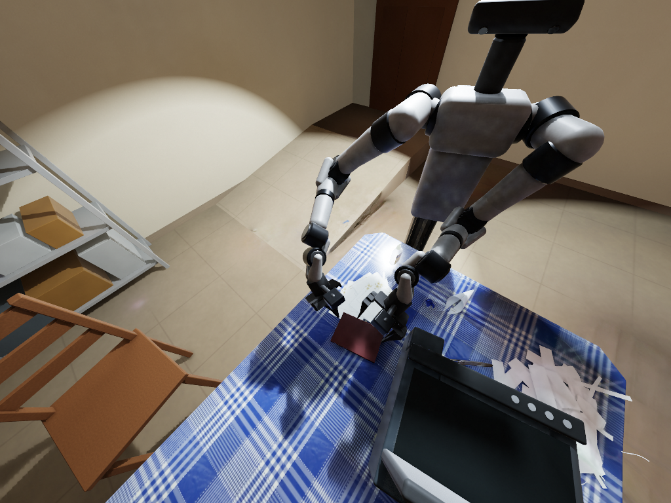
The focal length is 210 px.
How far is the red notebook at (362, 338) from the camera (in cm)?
66.6
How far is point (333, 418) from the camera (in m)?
0.56
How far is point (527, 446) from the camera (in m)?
0.41
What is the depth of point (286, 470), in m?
0.51
